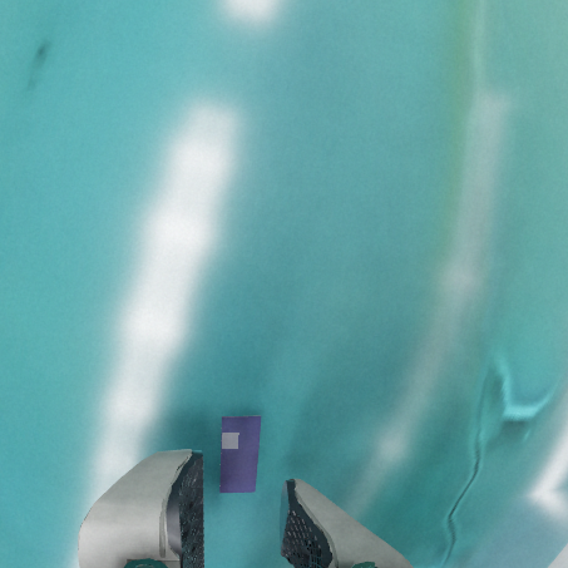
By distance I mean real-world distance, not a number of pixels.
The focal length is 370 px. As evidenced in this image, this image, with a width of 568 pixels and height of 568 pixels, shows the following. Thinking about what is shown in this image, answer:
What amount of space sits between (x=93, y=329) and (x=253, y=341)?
48mm

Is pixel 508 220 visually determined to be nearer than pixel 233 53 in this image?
No

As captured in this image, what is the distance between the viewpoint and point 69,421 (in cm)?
10.4

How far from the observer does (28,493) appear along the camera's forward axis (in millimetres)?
107

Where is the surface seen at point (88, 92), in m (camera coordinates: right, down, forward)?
(-0.055, -0.054, 0.085)

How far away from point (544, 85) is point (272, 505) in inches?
7.69

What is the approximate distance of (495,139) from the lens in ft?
0.37

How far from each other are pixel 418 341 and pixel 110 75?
0.13m

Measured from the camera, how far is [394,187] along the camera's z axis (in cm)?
10.9

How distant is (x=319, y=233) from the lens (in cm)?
10.7

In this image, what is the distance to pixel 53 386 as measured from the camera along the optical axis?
3.96 inches

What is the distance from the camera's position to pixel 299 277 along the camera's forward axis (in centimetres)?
10.8

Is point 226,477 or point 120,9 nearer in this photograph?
point 120,9

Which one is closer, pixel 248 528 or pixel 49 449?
pixel 49 449

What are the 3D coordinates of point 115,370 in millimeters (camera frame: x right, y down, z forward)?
(-50, 28, 103)

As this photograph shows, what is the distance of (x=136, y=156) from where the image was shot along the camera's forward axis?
92 millimetres

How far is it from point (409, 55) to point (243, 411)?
126mm
